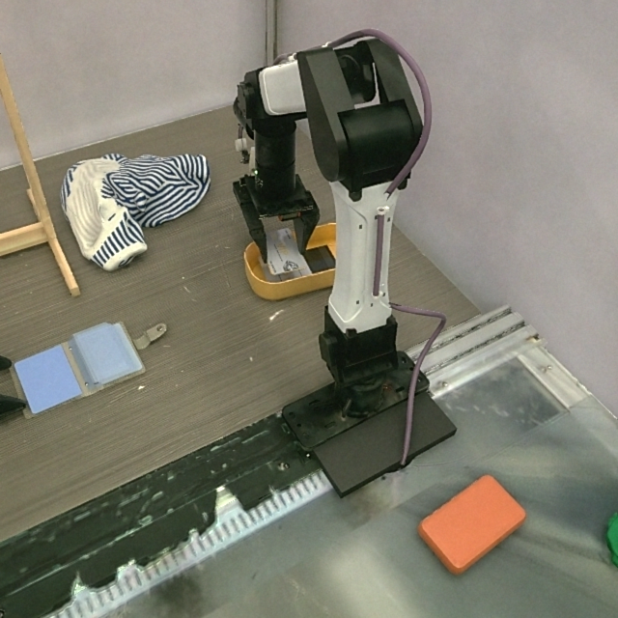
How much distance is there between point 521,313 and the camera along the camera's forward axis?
3.373 ft

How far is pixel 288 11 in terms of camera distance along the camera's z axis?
4.223 ft

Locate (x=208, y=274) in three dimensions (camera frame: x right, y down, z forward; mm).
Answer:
(-161, -55, 1063)

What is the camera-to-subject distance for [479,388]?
932mm

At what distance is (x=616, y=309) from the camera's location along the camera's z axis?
863 mm

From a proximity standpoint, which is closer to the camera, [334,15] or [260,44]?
[334,15]

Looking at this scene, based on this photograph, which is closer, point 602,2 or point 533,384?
point 602,2

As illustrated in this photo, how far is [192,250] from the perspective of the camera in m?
1.10

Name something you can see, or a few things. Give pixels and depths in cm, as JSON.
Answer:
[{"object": "wooden clothes rack", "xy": [44, 223], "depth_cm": 104.8}, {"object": "grey card holder", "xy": [80, 367], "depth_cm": 92.5}, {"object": "yellow oval tray", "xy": [266, 293], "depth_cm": 101.3}, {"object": "silver credit card", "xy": [284, 239], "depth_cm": 103.2}]

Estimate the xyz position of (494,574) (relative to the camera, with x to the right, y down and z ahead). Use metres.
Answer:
(0.213, 0.304, 0.763)

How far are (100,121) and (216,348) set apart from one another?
1.991 feet

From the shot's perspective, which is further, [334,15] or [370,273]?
[334,15]

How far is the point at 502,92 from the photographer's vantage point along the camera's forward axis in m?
0.89

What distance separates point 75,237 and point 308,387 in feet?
1.59

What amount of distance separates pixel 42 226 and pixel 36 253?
4.9 centimetres

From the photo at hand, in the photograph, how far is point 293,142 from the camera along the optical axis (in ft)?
2.92

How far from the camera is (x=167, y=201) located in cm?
113.3

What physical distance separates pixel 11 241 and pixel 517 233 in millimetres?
775
